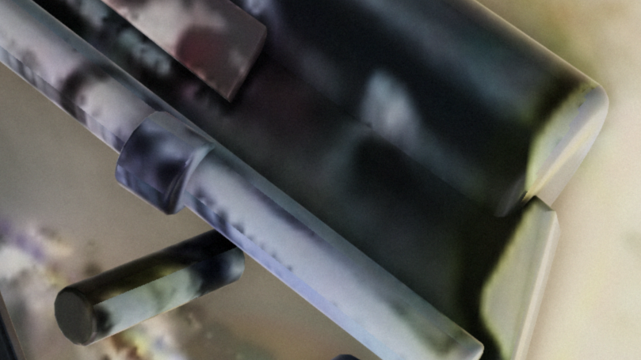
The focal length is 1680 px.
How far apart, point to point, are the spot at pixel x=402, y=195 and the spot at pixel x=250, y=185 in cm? 3.1 centimetres.
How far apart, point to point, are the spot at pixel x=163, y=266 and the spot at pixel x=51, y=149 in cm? 7.4 centimetres.
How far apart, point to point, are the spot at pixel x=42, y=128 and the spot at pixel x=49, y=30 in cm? 5.5 centimetres.
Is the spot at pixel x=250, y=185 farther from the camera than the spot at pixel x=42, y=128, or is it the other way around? The spot at pixel x=42, y=128.
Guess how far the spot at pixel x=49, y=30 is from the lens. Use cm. 31.5 centimetres.
